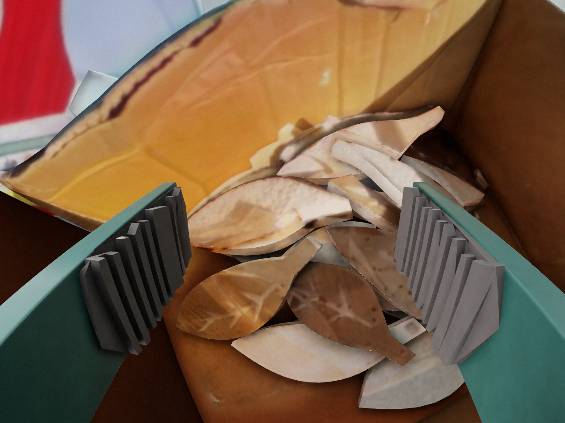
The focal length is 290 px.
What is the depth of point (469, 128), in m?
0.182
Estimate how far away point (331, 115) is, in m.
0.186
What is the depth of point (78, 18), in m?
0.076
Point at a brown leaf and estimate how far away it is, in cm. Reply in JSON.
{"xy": [220, 305], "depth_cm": 16.9}
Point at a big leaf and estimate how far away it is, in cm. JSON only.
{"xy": [281, 216], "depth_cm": 17.1}
